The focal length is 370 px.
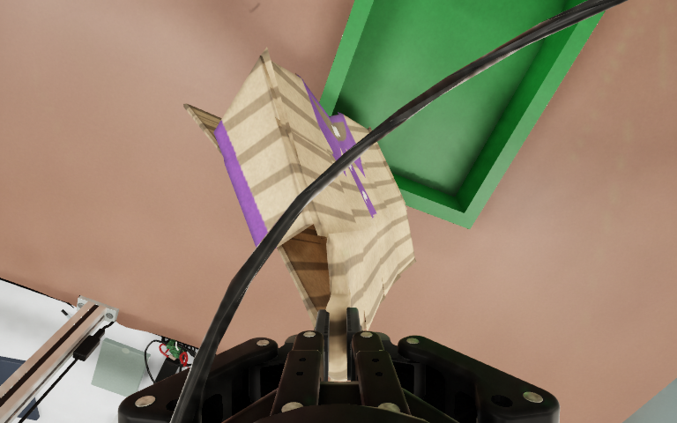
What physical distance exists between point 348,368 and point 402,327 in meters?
0.636

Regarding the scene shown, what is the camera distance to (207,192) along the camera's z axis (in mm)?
653

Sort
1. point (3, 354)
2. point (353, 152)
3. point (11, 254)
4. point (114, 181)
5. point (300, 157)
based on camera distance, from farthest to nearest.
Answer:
point (3, 354) > point (11, 254) > point (114, 181) > point (300, 157) > point (353, 152)

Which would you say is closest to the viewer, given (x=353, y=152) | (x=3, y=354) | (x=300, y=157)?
(x=353, y=152)

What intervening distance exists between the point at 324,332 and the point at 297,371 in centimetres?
4.9

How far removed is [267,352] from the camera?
14.1 cm

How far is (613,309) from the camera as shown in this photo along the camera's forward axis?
71.3cm

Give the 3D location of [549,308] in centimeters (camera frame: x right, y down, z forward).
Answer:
(41.4, 19.1, 72.0)

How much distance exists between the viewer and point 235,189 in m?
0.262

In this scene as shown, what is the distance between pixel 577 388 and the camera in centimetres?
80.7

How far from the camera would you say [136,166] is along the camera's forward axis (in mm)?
639

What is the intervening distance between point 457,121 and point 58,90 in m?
0.638

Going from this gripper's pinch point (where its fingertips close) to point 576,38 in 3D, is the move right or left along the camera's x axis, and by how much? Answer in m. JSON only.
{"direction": "right", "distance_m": 0.298}

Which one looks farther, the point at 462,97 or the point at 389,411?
the point at 462,97

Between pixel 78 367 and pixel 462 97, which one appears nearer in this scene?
pixel 462 97

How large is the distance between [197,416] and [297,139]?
0.577 ft

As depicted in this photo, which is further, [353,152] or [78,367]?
[78,367]

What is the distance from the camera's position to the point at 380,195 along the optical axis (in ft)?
1.447

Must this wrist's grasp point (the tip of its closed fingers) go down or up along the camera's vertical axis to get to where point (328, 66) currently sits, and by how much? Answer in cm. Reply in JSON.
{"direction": "up", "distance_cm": 28.0}

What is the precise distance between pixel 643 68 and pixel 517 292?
0.415 metres

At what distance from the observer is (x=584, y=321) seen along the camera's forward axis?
2.390 ft

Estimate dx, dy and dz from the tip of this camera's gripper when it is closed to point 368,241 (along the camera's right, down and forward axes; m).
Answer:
(0.026, -0.036, 0.119)

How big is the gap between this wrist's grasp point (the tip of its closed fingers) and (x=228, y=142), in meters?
0.155

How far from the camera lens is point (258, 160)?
9.75 inches

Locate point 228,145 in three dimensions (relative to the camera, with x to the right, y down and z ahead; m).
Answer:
(-0.080, -0.048, 0.268)

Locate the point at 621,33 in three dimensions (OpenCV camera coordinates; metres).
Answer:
(0.396, -0.249, 0.513)

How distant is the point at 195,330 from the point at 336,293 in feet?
2.308
